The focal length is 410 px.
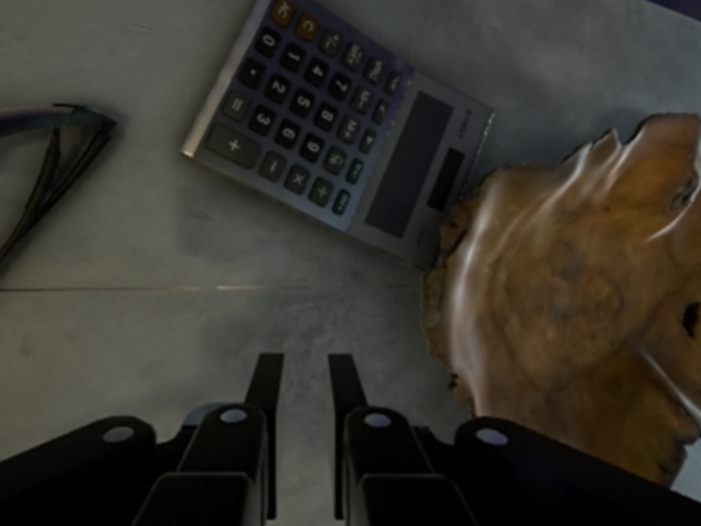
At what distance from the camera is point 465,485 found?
72 millimetres

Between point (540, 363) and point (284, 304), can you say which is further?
point (540, 363)

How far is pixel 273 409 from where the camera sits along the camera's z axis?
0.279 ft

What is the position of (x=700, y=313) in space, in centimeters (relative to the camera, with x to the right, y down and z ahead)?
(24.5, 3.0, 33.4)

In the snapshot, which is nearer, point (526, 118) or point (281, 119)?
point (281, 119)

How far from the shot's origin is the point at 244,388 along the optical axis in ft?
0.684

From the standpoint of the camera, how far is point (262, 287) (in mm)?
206

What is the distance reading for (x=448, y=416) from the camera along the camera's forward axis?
27.4cm

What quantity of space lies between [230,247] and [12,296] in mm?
92

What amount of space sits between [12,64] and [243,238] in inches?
4.78

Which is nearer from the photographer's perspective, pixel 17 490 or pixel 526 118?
pixel 17 490

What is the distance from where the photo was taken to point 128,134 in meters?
0.165

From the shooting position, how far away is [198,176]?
18.3cm

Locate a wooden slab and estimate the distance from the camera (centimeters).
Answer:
[636,241], 31.2 centimeters

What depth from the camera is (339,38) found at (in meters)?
0.191

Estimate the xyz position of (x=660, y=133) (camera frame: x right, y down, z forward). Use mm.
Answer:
(191, -85, 272)

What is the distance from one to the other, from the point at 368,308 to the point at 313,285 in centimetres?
3.7

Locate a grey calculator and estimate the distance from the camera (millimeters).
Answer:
[270,102], 182 millimeters

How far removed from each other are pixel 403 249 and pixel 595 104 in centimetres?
20.7
